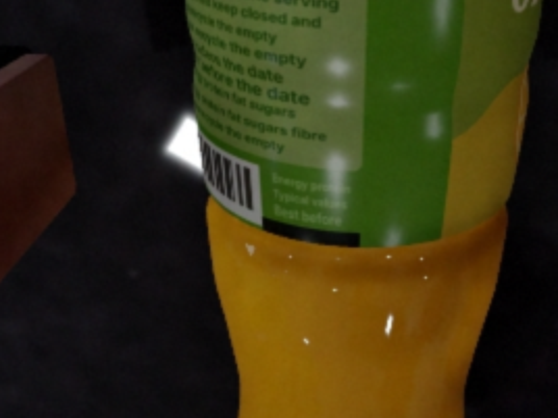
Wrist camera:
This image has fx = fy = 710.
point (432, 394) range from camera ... 4.2in
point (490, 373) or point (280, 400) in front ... point (280, 400)
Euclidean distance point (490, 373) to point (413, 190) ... 3.4in
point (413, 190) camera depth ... 3.3in
